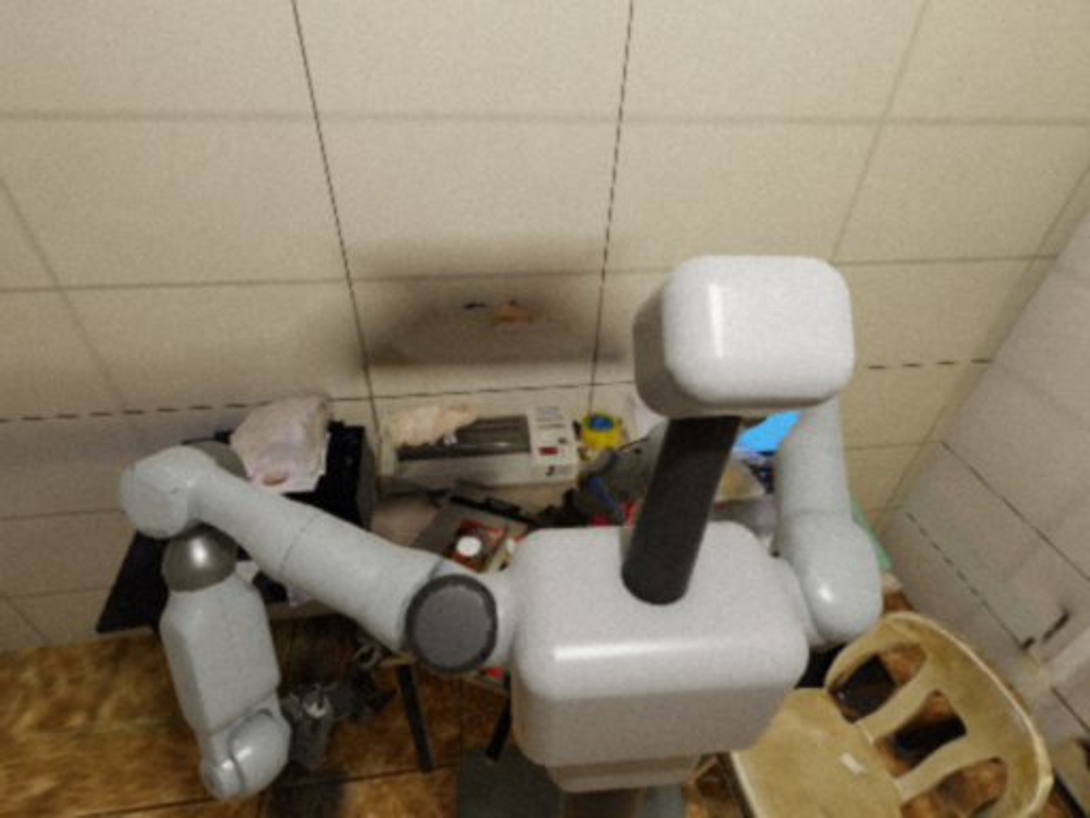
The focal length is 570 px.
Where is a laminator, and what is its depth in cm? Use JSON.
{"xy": [526, 446], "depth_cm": 149.7}
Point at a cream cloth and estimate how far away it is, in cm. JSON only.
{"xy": [441, 424], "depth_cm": 146.1}
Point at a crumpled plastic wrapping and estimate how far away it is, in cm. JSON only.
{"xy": [294, 452], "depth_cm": 128.4}
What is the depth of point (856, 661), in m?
1.335
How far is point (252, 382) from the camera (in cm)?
144.2
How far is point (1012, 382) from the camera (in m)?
1.736
